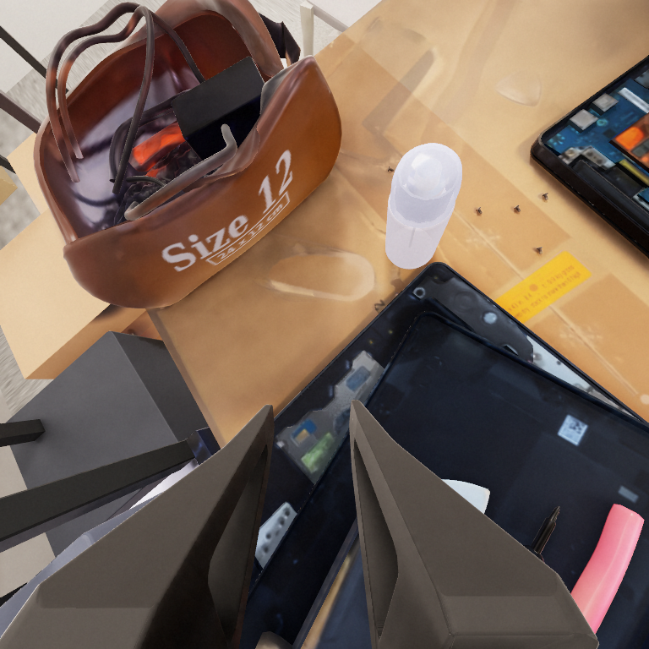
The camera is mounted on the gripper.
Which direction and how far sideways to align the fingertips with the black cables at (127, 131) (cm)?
left by 15.3 cm
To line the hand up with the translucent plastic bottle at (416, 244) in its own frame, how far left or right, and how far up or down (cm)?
right by 6.8 cm, up by 4.8 cm
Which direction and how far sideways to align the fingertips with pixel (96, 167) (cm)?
left by 18.6 cm
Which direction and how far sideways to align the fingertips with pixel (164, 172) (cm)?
left by 13.7 cm
